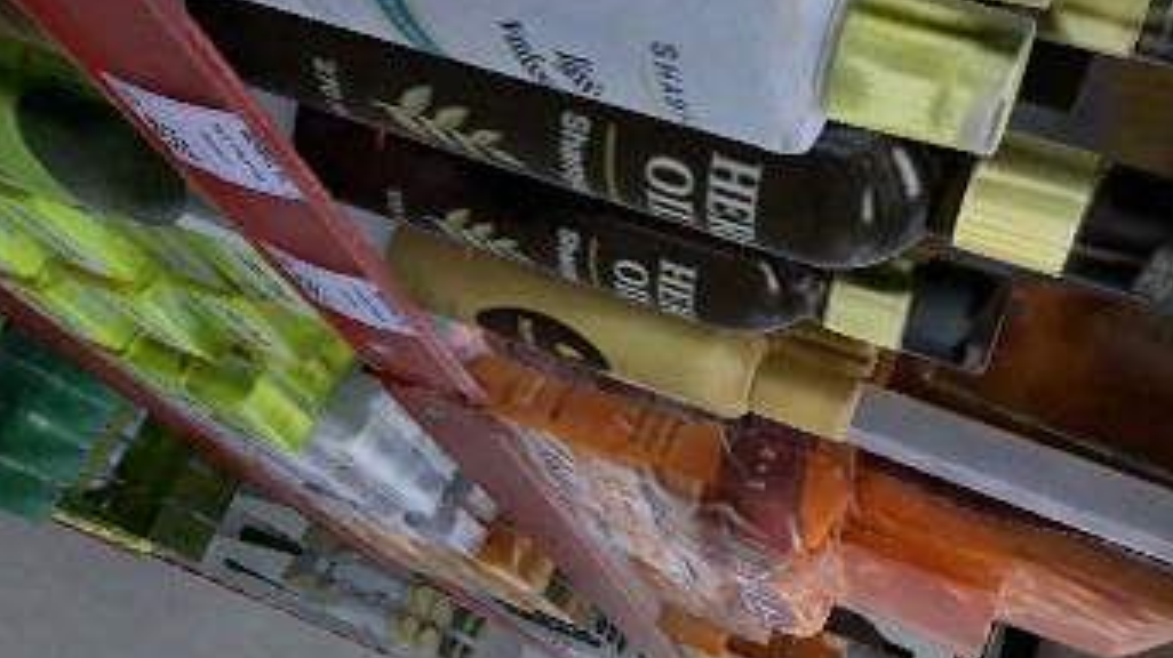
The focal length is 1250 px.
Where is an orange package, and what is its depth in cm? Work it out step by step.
Pixel: (718, 491)
Opposite edges: (532, 460), (1145, 648)
Apparent size = √((1145 - 532)² + (648 - 460)²) = 641 px
Physical size ≈ 23.7 cm
Depth = focal length × physical size / apparent size = 1250 × 23.7 / 641 = 46.2 cm
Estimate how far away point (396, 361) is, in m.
0.446
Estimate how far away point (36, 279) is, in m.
0.626
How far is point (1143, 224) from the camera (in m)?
0.228
